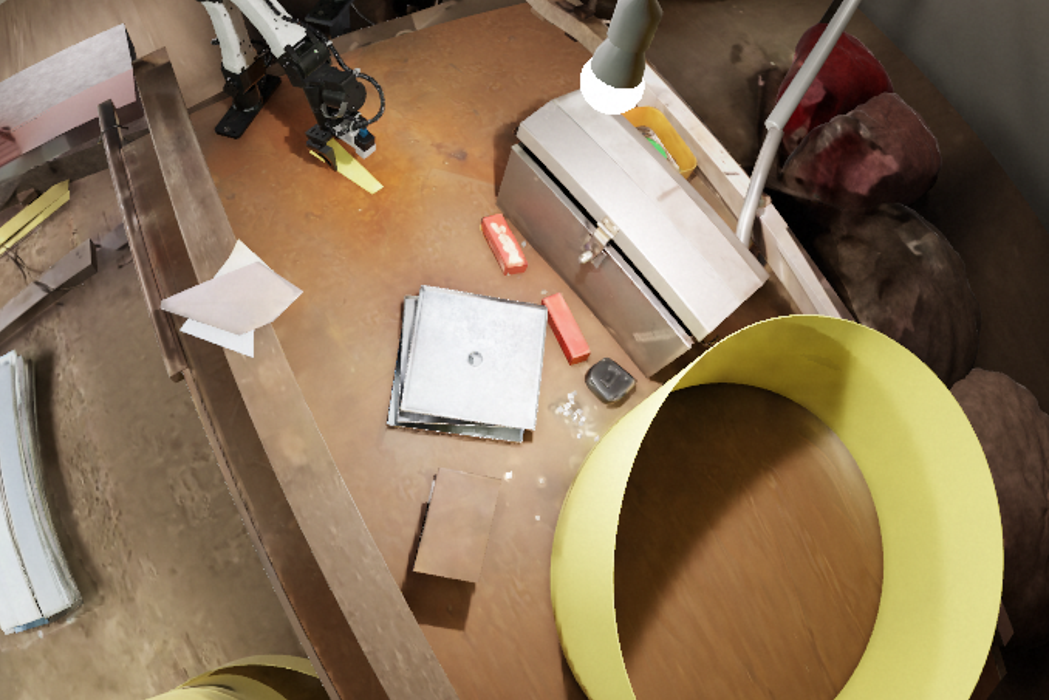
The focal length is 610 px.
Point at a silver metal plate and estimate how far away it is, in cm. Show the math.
Location: (505, 332)
Edge pixels: (410, 347), (541, 367)
Apparent size = sqrt((541 - 410)^2 + (367 - 347)^2) = 133 px
Actual size: about 23.2 cm
Distance = focal length * actual size / apparent size = 610 * 23.2 / 133 = 106.4 cm
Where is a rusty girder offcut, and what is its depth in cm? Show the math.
Location: (451, 508)
Edge pixels: (445, 577), (468, 472)
Apparent size = sqrt((468 - 445)^2 + (577 - 472)^2) = 107 px
Actual size: about 16.4 cm
Distance = focal length * actual size / apparent size = 610 * 16.4 / 107 = 93.5 cm
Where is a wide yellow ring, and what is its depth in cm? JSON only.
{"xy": [868, 406], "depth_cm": 95.5}
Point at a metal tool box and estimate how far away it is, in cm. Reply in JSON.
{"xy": [551, 166], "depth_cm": 94.5}
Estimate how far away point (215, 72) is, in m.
2.186
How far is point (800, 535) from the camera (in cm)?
101.7
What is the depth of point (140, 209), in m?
1.146
